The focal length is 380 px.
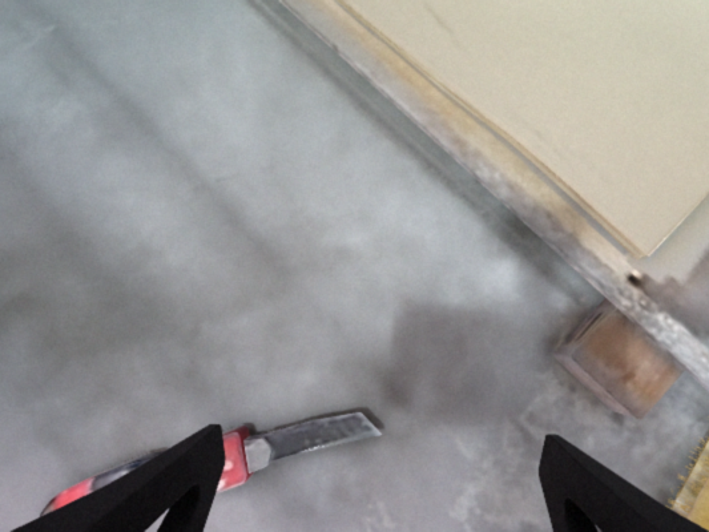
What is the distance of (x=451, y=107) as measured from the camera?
25.8cm

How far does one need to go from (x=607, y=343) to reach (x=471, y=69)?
7.63 inches

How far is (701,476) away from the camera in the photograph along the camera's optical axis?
226 mm

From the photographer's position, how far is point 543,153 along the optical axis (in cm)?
23.0

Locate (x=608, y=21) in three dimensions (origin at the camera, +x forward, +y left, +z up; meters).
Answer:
(0.241, -0.166, 0.159)

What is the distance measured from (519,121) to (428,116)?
0.06m

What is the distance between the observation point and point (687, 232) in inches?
8.87

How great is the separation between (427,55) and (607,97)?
0.383ft

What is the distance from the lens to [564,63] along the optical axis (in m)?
0.24

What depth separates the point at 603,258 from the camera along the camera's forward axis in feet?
0.75

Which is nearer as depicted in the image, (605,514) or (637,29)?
(605,514)

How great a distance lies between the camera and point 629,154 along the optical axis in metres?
0.22

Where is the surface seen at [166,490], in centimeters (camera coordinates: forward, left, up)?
(8.4, 3.9, -4.8)

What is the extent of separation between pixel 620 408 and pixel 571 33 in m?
0.24

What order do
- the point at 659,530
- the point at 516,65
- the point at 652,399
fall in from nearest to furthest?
the point at 659,530
the point at 652,399
the point at 516,65

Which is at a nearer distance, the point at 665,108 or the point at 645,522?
the point at 645,522

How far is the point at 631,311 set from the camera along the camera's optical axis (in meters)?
0.22
